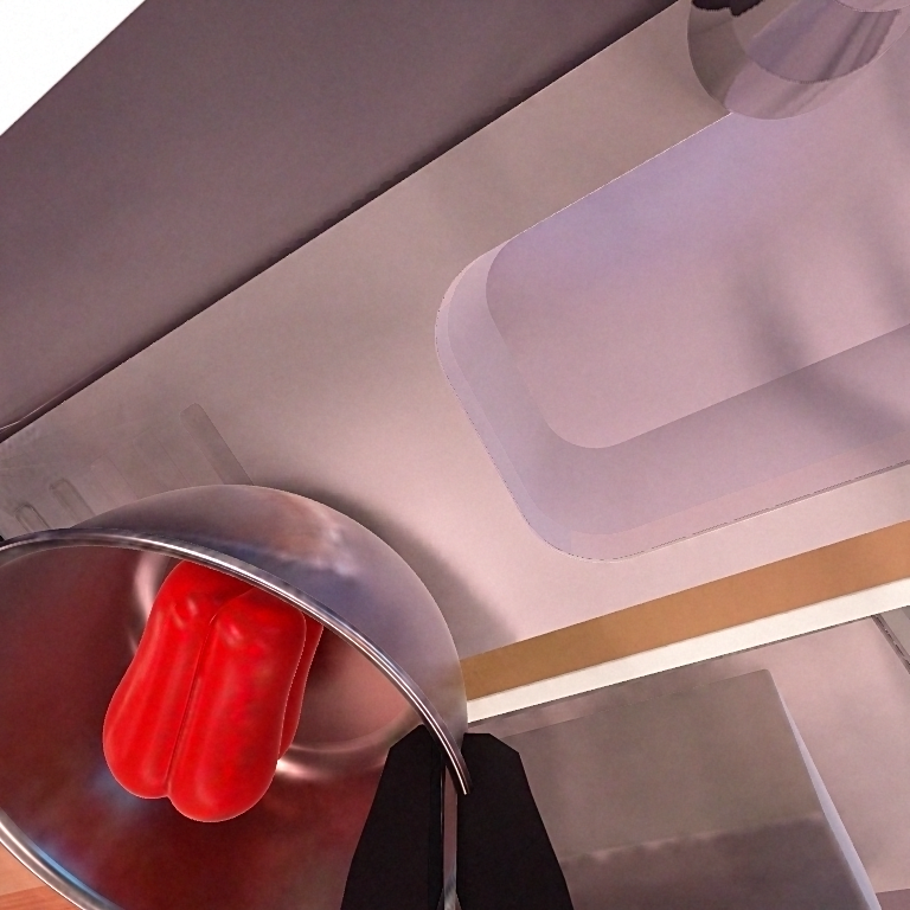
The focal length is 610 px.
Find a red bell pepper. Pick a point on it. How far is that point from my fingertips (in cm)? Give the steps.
Where the fingertips would meet: pixel (453, 769), depth ≈ 12.6 cm
Red bell pepper: pixel (204, 649), depth ≈ 12.4 cm
Ahead = object depth - fingertip depth = 12.4 - 12.6 = -0.2 cm
Right of the fingertips ≈ -5.1 cm
Down from the fingertips ≈ -2.5 cm
Straight-line distance = sqrt(ahead^2 + right^2 + down^2) = sqrt((-0.2)^2 + (-5.1)^2 + (-2.5)^2) = 5.7 cm
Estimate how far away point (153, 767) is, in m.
0.130
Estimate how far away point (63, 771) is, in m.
0.153
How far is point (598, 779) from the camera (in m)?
0.529
